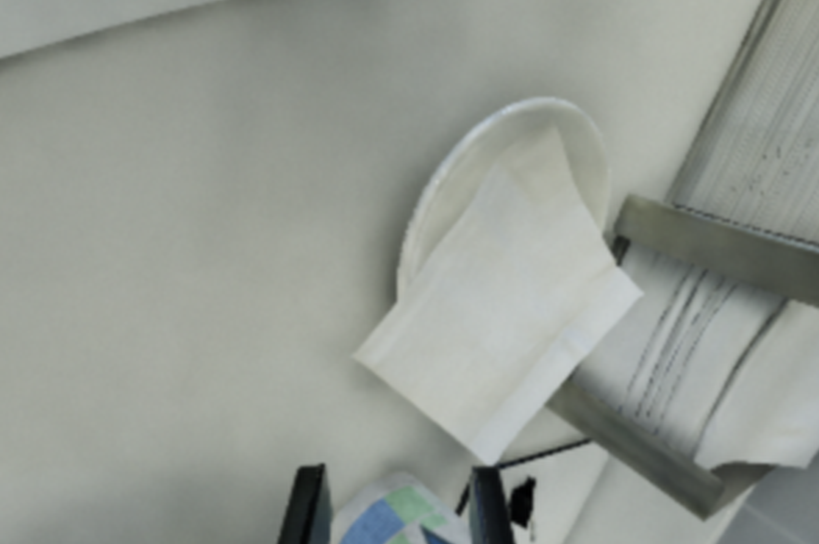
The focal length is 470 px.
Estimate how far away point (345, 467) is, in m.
0.224
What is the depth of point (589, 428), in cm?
27.7
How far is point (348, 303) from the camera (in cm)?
18.1
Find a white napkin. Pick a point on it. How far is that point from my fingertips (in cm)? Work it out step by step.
Where the fingertips would meet: pixel (400, 483), depth ≈ 12.9 cm
White napkin: pixel (531, 240), depth ≈ 21.2 cm
Ahead = object depth - fingertip depth = 21.2 - 12.9 = 8.3 cm
Right of the fingertips ≈ 5.7 cm
Down from the fingertips ≈ -7.9 cm
Total distance = √(ahead² + right² + down²) = √(8.3² + 5.7² + (-7.9)²) = 12.8 cm
